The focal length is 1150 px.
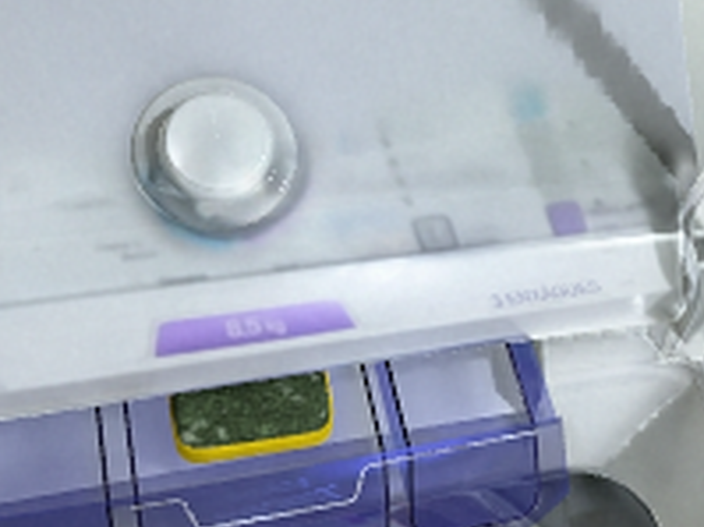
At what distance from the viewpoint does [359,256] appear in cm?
54.8

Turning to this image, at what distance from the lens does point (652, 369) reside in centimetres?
59.6

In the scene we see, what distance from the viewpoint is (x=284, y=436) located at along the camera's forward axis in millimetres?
564

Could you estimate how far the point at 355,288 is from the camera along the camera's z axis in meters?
0.547

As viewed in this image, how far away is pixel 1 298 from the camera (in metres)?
0.522

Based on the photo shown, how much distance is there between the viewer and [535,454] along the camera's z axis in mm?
559
